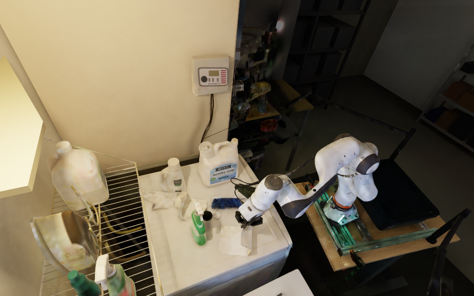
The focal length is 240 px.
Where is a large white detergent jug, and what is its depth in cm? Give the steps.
Location: (221, 167)
Endpoints: (214, 143), (223, 182)
Size in the image = sqrt((223 - 214)^2 + (182 - 143)^2) = 40 px
Actual size: about 23.8 cm
Distance from the camera = focal length * actual size / size in the image = 240 * 23.8 / 40 = 142.8 cm
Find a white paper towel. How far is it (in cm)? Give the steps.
Location: (229, 234)
Endpoints: (235, 226), (235, 255)
Size in the image = 255 - 226 = 29 px
Actual size: about 14.6 cm
Distance from the camera = focal length * actual size / size in the image = 240 * 14.6 / 29 = 120.8 cm
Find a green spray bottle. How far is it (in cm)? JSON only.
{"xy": [115, 279], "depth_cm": 60.7}
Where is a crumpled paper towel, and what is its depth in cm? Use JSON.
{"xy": [157, 198], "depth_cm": 128.9}
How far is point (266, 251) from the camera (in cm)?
115.7
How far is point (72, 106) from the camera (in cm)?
112.5
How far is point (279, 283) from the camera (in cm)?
114.0
